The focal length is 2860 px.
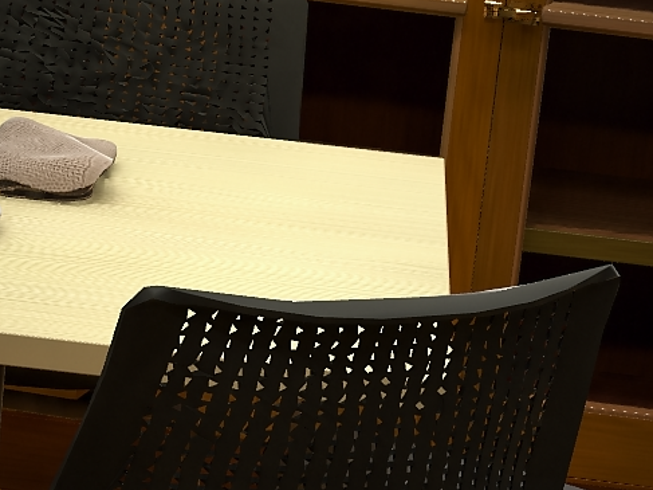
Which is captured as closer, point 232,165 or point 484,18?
point 232,165

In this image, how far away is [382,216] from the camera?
9.439ft

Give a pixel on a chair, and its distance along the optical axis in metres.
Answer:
(106,439), 2.032 metres

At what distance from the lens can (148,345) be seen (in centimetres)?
199.1

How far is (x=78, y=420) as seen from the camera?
4.004 metres

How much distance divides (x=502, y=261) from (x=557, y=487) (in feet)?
5.374

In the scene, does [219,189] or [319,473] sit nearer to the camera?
[319,473]

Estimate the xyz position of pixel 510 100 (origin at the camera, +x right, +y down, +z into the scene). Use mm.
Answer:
(247, -195, 3856)

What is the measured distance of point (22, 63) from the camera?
136.40 inches

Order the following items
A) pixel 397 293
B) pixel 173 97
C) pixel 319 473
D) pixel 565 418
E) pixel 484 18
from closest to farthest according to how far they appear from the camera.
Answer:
1. pixel 319 473
2. pixel 565 418
3. pixel 397 293
4. pixel 173 97
5. pixel 484 18

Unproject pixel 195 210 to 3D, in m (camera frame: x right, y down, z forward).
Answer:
(-0.129, -0.034, 2.815)

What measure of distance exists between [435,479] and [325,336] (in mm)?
177

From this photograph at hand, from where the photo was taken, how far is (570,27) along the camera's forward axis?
12.546 feet

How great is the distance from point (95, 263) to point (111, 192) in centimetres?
29.3

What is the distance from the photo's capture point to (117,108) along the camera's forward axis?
346.6cm

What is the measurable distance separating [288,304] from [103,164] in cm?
84.5

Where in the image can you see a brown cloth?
(43,160)

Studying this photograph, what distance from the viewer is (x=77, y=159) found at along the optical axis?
2795 mm

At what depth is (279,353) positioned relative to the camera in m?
2.027
